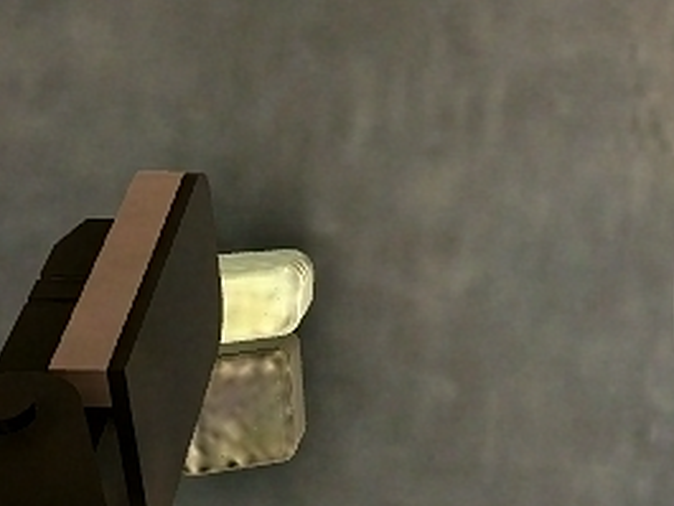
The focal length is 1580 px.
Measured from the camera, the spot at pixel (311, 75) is 29.3 cm away.
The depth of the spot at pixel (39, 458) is 12.7 cm.
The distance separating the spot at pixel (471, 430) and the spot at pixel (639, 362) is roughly 3.4 cm.
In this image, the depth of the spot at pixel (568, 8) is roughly 28.6 cm.
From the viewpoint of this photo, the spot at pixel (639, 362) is 29.5 cm away.
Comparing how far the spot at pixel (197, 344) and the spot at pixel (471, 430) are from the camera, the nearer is the spot at pixel (197, 344).
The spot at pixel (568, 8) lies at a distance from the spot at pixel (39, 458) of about 18.2 cm.
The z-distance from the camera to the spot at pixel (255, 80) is 29.4 cm.
